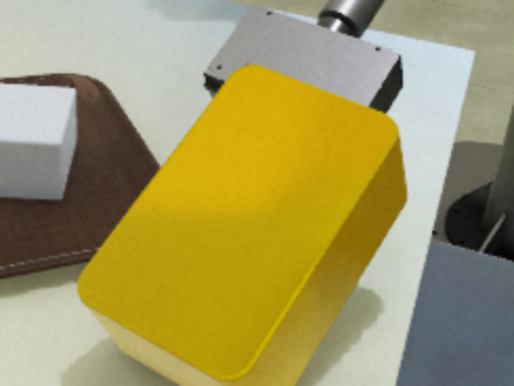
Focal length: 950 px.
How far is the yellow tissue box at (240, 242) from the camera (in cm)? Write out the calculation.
True size ~ 21.7 cm
Endpoints: (161, 373), (331, 94)
Size in the image = sqrt((331 - 161)**2 + (373 - 94)**2) = 327 px
Depth = focal length * true size / size in the image = 950 * 21.7 / 327 = 63.0 cm
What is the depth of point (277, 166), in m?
0.63
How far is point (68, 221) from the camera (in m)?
0.79
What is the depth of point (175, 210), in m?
0.63
